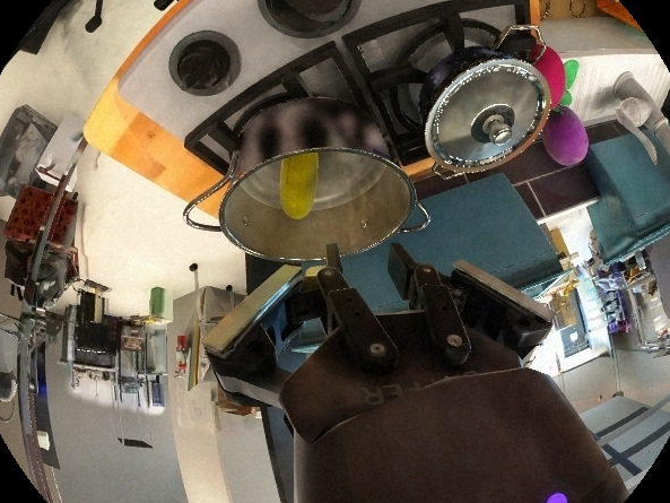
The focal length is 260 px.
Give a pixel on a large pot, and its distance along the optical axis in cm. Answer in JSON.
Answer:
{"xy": [347, 210], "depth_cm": 23.8}

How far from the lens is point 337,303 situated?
0.306 ft

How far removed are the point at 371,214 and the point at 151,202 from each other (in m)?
1.217

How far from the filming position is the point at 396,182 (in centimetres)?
18.7

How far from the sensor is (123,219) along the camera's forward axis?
3.491 ft

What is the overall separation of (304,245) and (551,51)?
0.280m

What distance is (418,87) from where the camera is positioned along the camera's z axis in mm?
162

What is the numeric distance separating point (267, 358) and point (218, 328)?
2.0 centimetres

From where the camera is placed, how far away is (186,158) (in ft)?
0.699

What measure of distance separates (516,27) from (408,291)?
0.539 feet

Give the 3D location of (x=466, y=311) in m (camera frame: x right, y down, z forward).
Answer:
(0.069, 0.031, 0.124)

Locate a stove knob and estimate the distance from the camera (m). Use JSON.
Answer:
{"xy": [197, 58], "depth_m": 0.109}

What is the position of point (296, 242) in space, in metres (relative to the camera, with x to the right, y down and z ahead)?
(-0.034, -0.008, 0.228)

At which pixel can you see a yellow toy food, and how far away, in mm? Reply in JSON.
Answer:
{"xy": [292, 199], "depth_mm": 194}

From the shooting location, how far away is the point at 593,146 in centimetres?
16.9

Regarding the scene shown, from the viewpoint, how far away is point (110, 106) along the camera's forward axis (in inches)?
5.32

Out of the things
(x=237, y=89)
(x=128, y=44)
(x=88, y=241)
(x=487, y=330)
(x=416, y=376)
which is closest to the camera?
(x=416, y=376)

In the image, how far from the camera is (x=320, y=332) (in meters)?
0.236

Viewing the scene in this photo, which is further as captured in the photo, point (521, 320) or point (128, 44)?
point (128, 44)

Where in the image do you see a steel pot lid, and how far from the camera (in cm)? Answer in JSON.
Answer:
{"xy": [469, 115], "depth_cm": 13.1}
